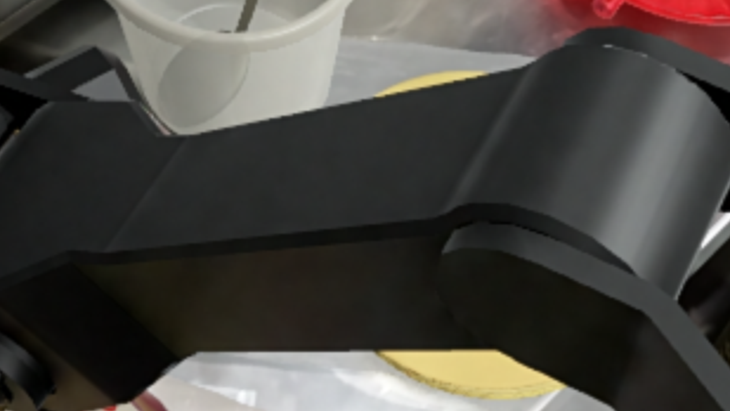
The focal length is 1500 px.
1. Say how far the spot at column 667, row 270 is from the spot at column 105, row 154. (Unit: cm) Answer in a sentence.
The distance separating the spot at column 667, row 270 and the spot at column 105, row 154 is roughly 16.7 cm.
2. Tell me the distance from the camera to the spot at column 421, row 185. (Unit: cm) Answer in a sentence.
The distance from the camera to the spot at column 421, row 185 is 25.4 cm.
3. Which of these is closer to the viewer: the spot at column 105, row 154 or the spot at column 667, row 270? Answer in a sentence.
In this photo, of the spot at column 105, row 154 and the spot at column 667, row 270, the one closer to the camera is the spot at column 667, row 270.
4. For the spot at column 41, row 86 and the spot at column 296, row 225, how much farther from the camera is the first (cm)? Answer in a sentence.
In this image, the spot at column 41, row 86 is behind the spot at column 296, row 225 by roughly 13.2 cm.
